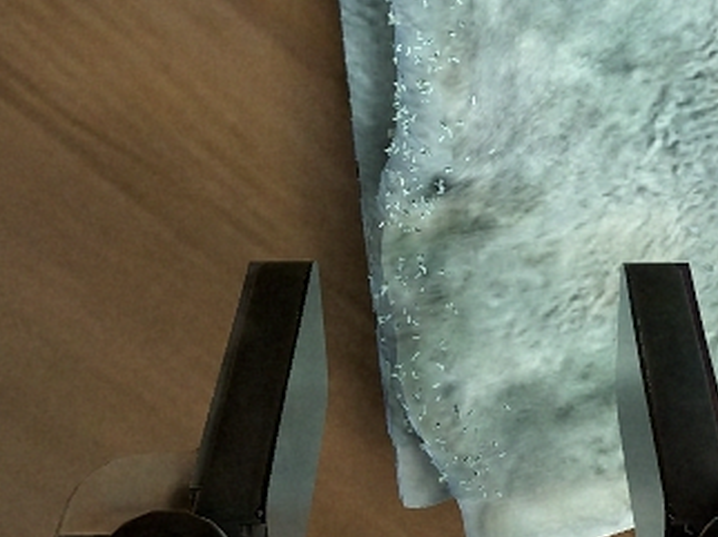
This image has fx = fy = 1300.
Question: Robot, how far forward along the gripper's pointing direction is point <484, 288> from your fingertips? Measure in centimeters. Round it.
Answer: 5 centimeters

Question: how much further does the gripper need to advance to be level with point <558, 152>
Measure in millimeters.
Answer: 51 millimeters

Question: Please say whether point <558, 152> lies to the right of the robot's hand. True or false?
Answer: true

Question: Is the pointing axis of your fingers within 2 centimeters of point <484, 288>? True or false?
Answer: false

